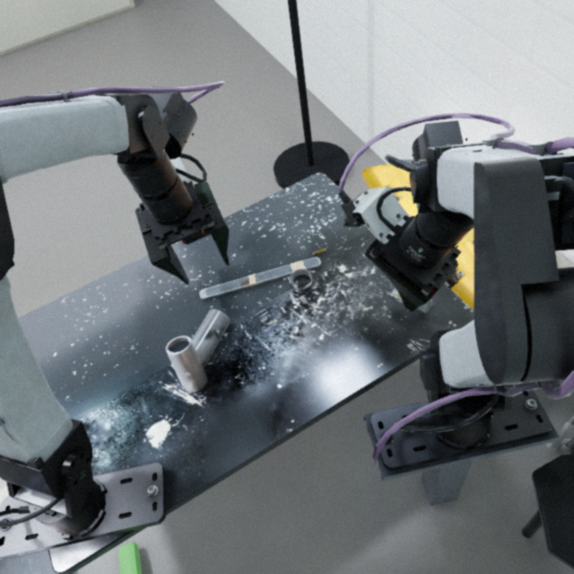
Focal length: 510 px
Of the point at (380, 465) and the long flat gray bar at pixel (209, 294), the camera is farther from the long flat gray bar at pixel (209, 294).
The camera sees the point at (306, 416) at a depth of 66.0 centimeters.
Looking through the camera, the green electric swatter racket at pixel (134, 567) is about 76.1 centimeters away.
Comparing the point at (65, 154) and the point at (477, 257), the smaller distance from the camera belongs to the point at (477, 257).
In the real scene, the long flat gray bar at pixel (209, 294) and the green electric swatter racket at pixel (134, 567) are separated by 42.1 centimeters, point to point.
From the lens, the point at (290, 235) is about 87.2 centimeters away.
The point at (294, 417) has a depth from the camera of 66.1 centimeters.
